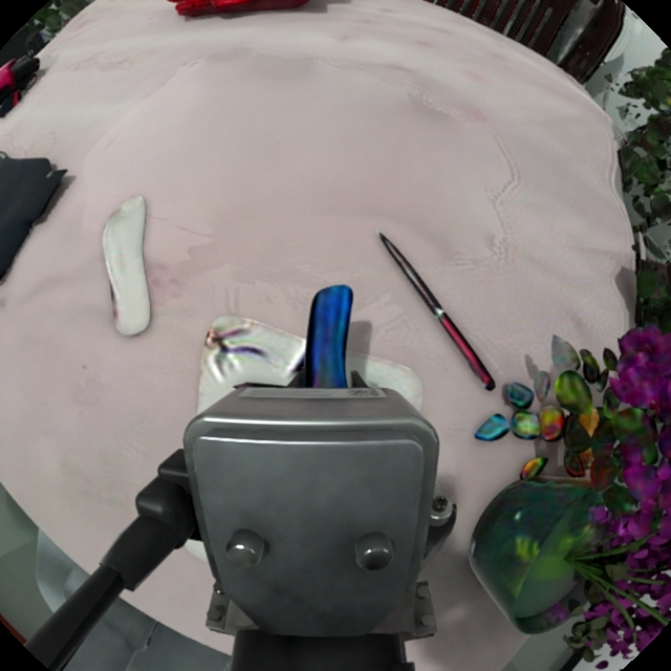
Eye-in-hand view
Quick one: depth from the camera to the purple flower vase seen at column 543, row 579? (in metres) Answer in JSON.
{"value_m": 0.177}

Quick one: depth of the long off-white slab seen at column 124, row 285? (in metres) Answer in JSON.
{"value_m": 0.258}

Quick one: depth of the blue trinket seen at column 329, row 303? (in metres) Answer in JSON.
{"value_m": 0.190}

